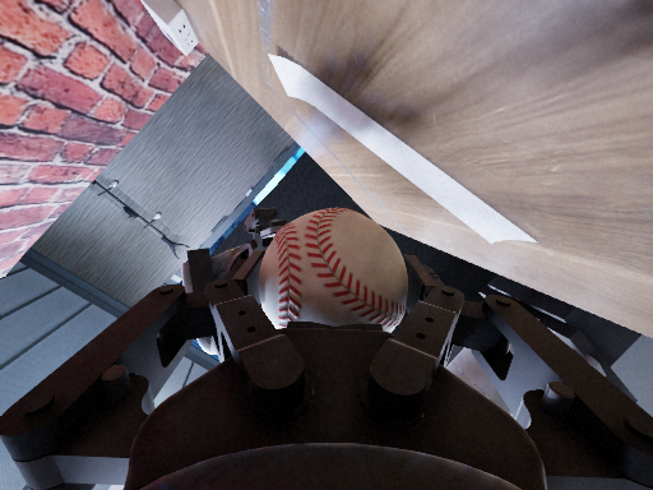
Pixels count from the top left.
Distance, the white power outlet box at (x=180, y=35) to the spot at pixel (x=336, y=346)? Answer in a sentence.
Answer:
Between the white power outlet box at (x=180, y=35) and the spot at pixel (x=336, y=346), the distance is 0.74 metres.
Tell me the distance from the viewpoint to the spot at pixel (x=549, y=225). Answer in a sentence.
Answer:
The spot at pixel (x=549, y=225) sits 0.23 metres from the camera.
nearer the camera? the white power outlet box at (x=180, y=35) or the white paper strip at (x=440, y=181)
Answer in a sentence.
Answer:
The white power outlet box at (x=180, y=35) and the white paper strip at (x=440, y=181) differ in depth, and the closer of them is the white paper strip.
